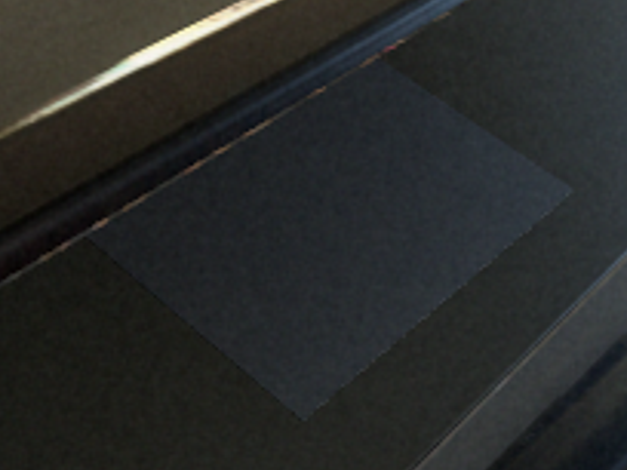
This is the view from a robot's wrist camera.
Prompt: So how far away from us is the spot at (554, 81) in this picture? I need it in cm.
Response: roughly 33.0 cm

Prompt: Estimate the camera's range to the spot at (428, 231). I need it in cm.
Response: roughly 27.0 cm

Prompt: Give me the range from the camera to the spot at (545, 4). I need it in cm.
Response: roughly 35.8 cm

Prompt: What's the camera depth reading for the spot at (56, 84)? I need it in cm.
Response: roughly 11.6 cm

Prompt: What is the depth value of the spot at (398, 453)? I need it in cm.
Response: roughly 22.2 cm

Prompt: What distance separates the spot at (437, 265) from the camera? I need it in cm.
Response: roughly 26.3 cm

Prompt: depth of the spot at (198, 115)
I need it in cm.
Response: roughly 10.9 cm

